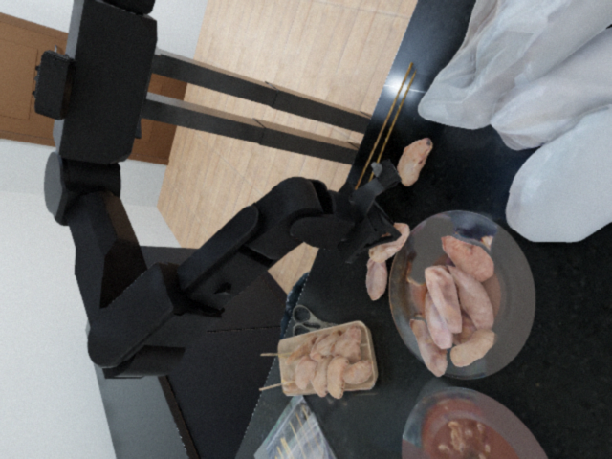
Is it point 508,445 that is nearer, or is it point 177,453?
point 508,445

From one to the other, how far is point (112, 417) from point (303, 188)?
189.7 centimetres

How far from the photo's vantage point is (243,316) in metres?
2.153

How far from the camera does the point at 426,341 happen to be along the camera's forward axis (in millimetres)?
650

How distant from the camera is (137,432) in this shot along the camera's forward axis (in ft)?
5.639

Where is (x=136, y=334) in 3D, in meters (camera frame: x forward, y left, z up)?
(0.581, 0.221, -0.136)

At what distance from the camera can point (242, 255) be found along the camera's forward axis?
22.34 inches

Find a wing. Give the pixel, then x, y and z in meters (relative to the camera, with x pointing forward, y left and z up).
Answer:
(386, 249), at (0.684, -0.124, -0.030)

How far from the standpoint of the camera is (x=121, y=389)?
75.27 inches

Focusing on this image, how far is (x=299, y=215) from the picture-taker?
1.774ft

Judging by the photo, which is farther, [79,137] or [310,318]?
[310,318]

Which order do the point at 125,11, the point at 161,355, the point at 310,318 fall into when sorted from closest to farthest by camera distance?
the point at 161,355 → the point at 125,11 → the point at 310,318

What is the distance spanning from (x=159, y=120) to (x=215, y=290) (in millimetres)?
503

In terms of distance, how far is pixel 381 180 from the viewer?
55.7 centimetres

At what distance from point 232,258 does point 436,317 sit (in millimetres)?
305

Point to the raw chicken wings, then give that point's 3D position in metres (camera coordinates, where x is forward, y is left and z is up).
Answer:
[317, 374], at (0.831, -0.022, -0.270)

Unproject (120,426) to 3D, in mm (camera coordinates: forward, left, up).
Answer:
(1885, 782, -835)

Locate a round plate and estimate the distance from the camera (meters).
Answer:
[508,263], 0.573 meters

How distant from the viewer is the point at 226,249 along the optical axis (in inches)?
22.21

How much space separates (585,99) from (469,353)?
341 mm

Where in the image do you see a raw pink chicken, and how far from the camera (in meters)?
(475, 264), 0.614 meters
